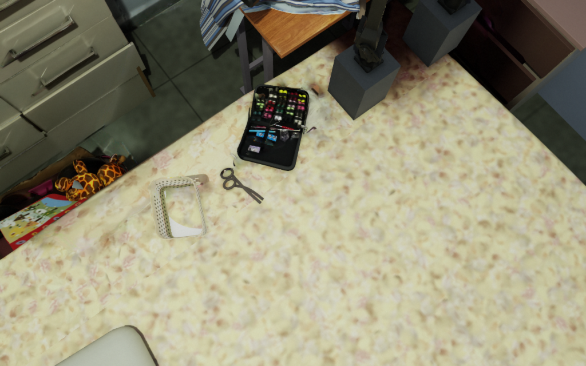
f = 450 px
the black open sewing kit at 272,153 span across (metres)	0.2
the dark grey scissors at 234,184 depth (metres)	1.4
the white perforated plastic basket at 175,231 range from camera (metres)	1.3
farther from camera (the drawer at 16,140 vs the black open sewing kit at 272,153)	drawer
